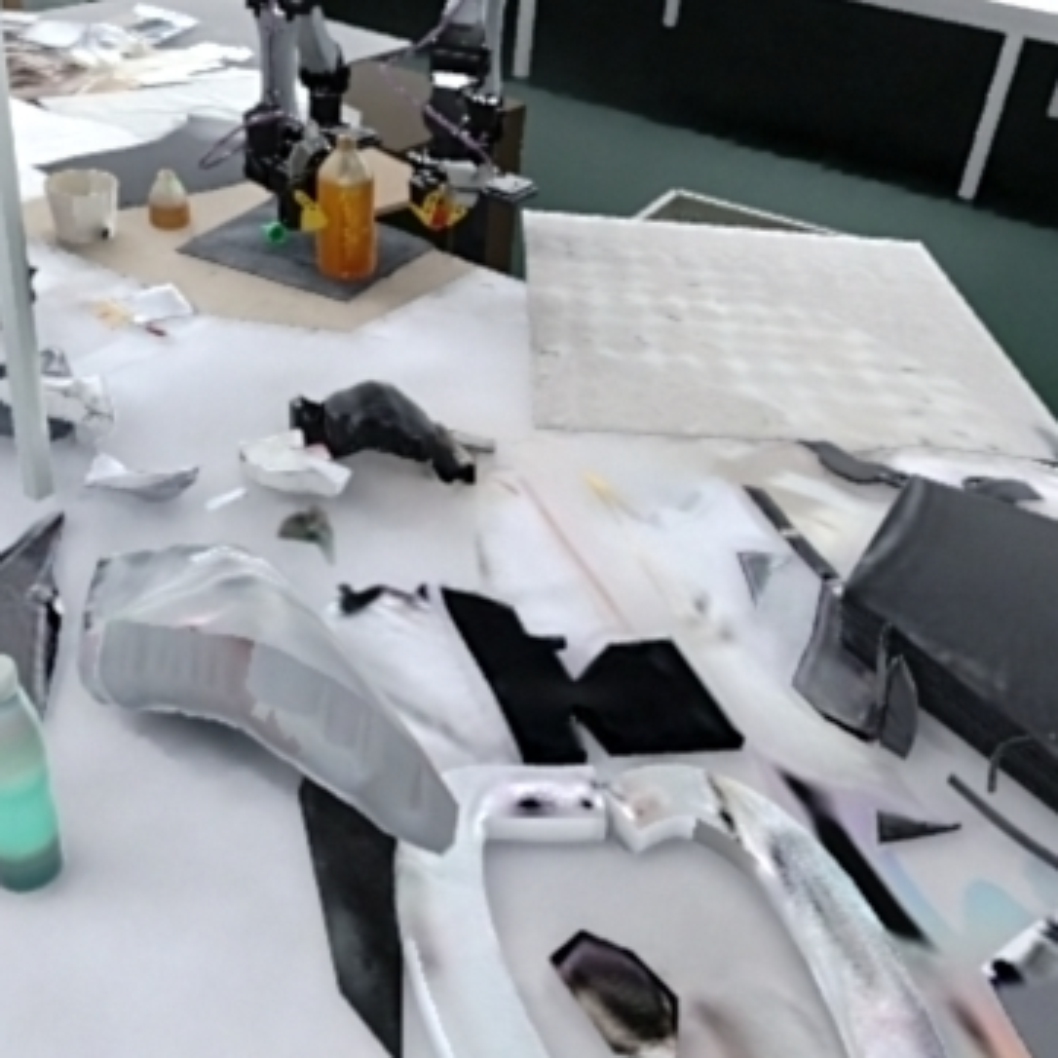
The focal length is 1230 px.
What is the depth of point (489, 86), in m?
2.010
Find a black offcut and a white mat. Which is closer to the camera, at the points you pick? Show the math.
Black offcut: at (615, 694), depth: about 119.7 cm
White mat: at (667, 366), depth: about 180.1 cm
Depths: 119.7 < 180.1
Closer to the camera: black offcut
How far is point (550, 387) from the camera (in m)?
1.718
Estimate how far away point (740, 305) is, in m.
2.004
